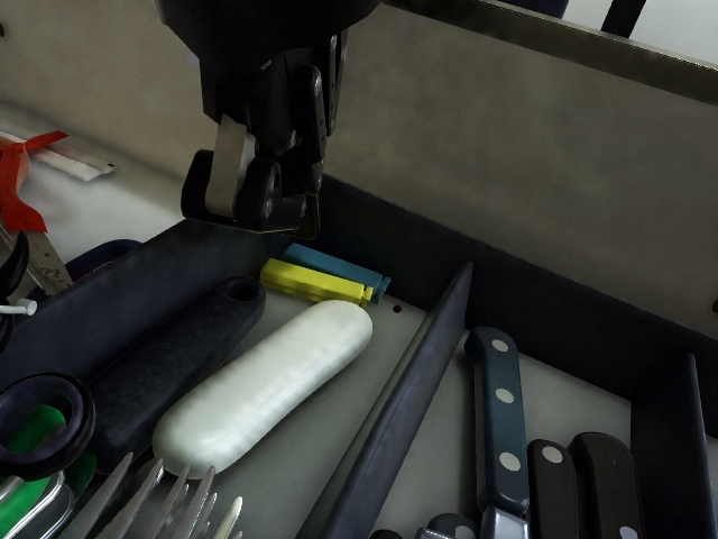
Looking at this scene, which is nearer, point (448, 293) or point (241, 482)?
point (241, 482)

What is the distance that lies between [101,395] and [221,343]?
0.05 m

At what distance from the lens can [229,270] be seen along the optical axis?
26.2 cm

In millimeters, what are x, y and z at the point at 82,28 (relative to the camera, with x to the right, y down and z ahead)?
(-177, -154, 354)

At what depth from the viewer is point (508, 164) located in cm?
27.7

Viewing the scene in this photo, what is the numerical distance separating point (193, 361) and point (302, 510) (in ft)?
0.21

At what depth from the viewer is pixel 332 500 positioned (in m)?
0.17

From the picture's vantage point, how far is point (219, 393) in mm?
190

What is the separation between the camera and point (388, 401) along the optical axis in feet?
0.61

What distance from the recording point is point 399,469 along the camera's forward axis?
8.10 inches

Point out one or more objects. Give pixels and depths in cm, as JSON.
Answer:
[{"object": "dark handled small scissors", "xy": [68, 440], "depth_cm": 14.3}, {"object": "blue bag clip", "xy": [316, 262], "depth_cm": 28.6}, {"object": "flat whitish strip", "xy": [56, 145], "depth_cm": 36.8}, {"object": "metal utensil", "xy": [34, 529], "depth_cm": 14.5}, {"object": "serving fork", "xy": [79, 523], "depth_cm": 14.7}, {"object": "yellow bag clip", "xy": [273, 271], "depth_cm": 27.2}]

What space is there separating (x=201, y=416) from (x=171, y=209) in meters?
0.19

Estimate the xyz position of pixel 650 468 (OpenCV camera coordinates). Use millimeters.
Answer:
(115, 78, 218)

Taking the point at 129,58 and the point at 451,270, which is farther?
the point at 129,58

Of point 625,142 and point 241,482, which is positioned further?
point 625,142

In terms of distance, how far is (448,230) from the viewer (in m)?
0.27

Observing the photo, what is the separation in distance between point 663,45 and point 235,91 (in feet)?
5.16

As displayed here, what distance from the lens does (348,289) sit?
0.27 meters
